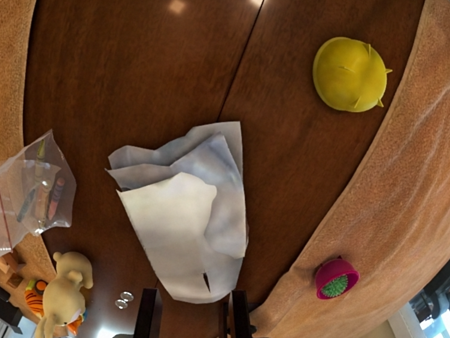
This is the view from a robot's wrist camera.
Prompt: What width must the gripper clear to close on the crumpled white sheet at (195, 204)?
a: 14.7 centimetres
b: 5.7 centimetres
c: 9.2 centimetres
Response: c

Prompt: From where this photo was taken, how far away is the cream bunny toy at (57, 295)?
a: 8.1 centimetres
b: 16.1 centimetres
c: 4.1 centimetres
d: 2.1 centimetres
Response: b

